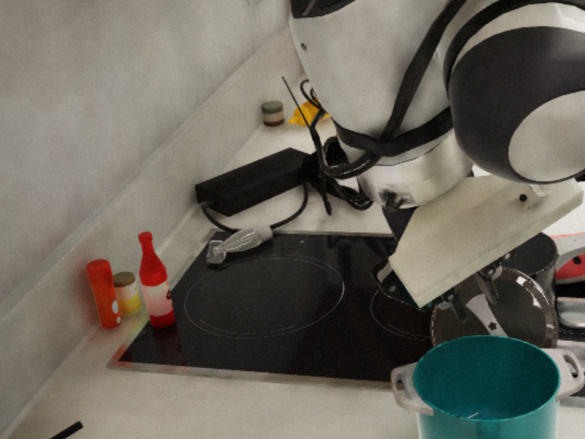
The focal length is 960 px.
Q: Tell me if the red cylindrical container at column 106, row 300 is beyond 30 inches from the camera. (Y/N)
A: Y.
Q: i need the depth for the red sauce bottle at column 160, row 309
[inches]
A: 39.4 inches.
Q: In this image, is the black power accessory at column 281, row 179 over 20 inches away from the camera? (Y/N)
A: Y.
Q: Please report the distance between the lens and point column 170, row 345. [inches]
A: 38.5 inches.
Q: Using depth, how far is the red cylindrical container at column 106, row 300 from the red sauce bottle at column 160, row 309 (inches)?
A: 2.4 inches.
